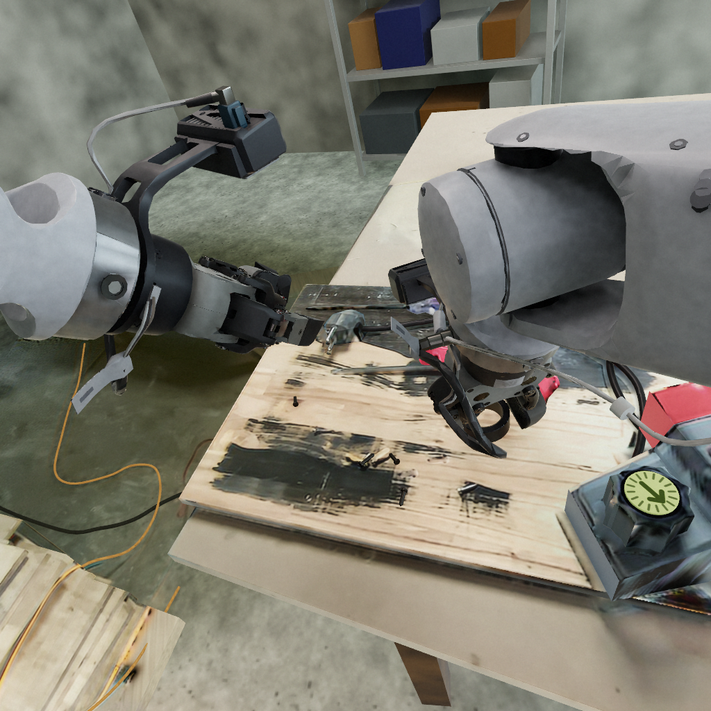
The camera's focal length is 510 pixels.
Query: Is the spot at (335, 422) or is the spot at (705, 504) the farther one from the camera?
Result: the spot at (335, 422)
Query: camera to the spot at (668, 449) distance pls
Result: 14.2 inches
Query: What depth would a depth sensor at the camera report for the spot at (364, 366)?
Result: 23.2 inches
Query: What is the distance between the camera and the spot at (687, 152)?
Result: 6.8 inches
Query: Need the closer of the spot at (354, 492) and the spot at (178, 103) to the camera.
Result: the spot at (178, 103)
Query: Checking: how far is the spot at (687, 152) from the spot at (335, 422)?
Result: 16.3 inches
